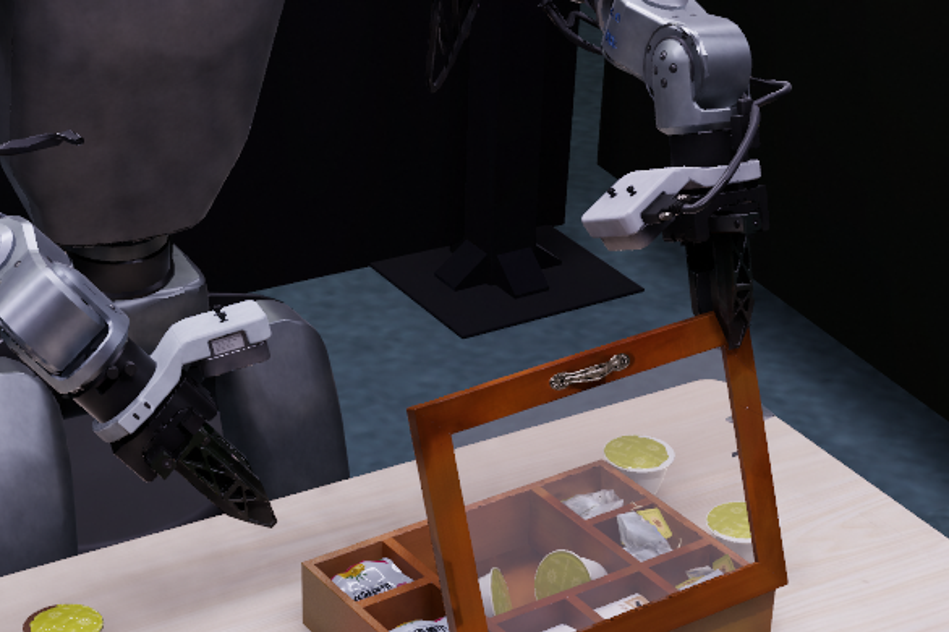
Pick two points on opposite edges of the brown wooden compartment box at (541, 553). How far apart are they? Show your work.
Physical size ≈ 32.5 cm
Edges: (309, 628), (772, 480)
Size in the image = √((772 − 309)² + (628 − 480)²) = 486 px
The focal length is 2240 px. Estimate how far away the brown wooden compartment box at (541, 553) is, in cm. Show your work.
Depth = focal length × physical size / size in the image = 2240 × 32.5 / 486 = 149.8 cm
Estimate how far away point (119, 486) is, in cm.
207.4
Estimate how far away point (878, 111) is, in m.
2.806
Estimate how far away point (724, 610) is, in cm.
148.8
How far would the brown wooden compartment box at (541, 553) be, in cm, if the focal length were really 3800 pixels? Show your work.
Depth = focal length × physical size / size in the image = 3800 × 32.5 / 486 = 254.1 cm
